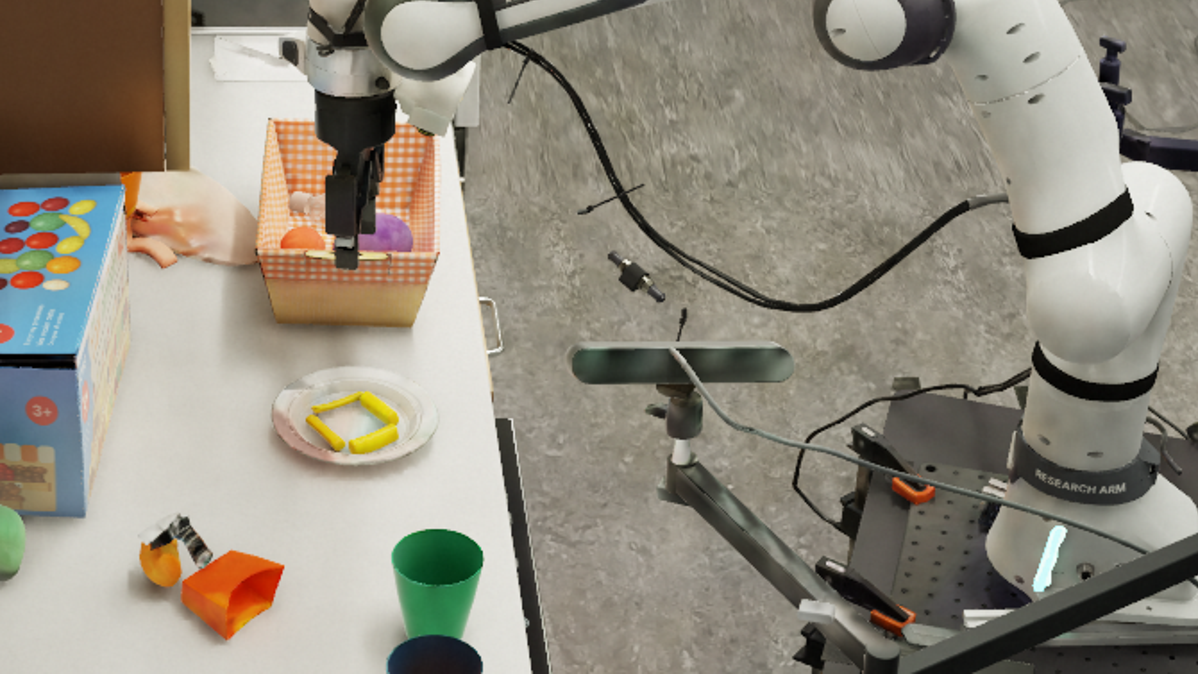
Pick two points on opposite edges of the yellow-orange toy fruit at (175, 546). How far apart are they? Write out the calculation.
Physical span ≈ 5.6 cm
Edges: (143, 569), (197, 532)
Span in the image = √((197 - 143)² + (569 - 532)²) = 65 px
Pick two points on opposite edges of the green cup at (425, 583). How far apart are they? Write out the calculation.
Physical span ≈ 6.9 cm
Edges: (395, 582), (477, 585)
Span in the image = √((477 - 395)² + (585 - 582)²) = 82 px
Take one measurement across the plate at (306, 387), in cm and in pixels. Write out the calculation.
Physical span ≈ 15.8 cm
Edges: (271, 415), (439, 415)
Span in the image = 439 - 271 = 168 px
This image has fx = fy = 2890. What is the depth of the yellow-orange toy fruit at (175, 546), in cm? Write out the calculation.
Depth = focal length × physical span / span in the image = 2890 × 5.6 / 65 = 249.0 cm
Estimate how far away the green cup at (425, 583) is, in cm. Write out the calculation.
Depth = focal length × physical span / span in the image = 2890 × 6.9 / 82 = 243.2 cm
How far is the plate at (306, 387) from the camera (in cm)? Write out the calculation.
Depth = focal length × physical span / span in the image = 2890 × 15.8 / 168 = 271.8 cm
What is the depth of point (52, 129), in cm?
214.6
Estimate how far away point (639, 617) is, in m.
3.901
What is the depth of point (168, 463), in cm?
268.0
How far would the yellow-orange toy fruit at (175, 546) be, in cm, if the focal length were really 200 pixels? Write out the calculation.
Depth = focal length × physical span / span in the image = 200 × 5.6 / 65 = 17.2 cm
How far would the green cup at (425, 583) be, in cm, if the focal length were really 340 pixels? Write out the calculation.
Depth = focal length × physical span / span in the image = 340 × 6.9 / 82 = 28.6 cm
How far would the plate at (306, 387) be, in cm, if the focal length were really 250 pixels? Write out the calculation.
Depth = focal length × physical span / span in the image = 250 × 15.8 / 168 = 23.5 cm
